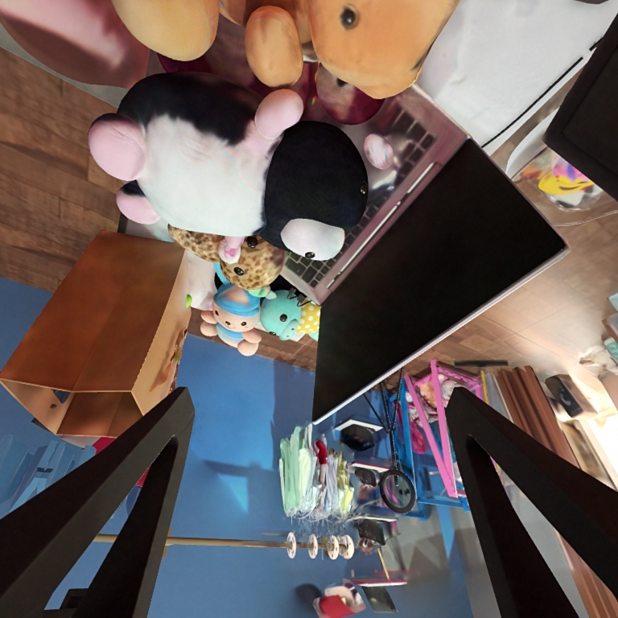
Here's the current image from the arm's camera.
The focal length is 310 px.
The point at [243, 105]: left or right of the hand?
Left, judging by the image.
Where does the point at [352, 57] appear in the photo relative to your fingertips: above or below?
The point at [352, 57] appears above the fingertips in the photo.
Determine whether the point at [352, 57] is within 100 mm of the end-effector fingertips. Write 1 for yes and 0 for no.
0
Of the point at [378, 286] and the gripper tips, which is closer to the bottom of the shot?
The gripper tips are closer to the bottom edge than the point at [378, 286].
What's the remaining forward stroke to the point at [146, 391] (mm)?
Around 242 mm forward.
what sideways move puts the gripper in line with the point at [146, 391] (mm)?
From here, 246 mm left.
